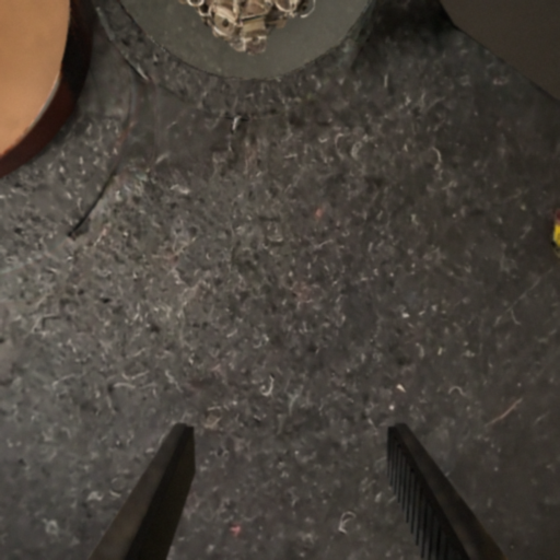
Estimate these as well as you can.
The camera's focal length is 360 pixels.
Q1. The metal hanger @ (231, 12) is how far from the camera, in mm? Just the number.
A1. 227

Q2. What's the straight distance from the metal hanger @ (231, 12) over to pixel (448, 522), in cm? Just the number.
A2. 27.9

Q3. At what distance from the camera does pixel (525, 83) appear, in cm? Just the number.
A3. 26.5

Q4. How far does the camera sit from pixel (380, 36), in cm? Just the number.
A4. 25.4

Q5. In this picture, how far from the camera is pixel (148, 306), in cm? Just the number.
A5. 28.9

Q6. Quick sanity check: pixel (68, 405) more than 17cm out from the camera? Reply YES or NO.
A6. YES.

